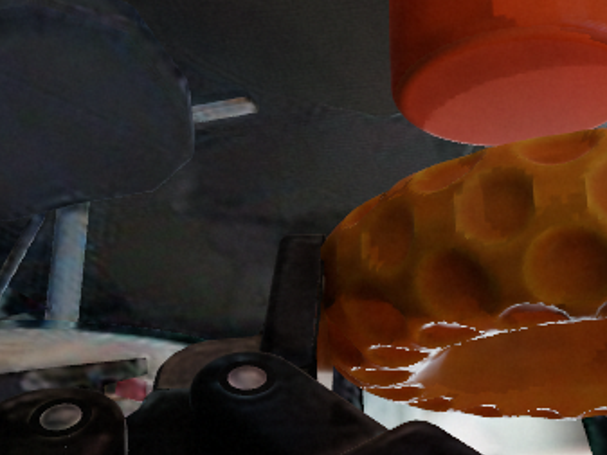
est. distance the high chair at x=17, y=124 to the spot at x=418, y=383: 122.5 cm
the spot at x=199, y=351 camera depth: 12.9 cm
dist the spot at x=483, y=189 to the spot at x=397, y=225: 1.3 cm
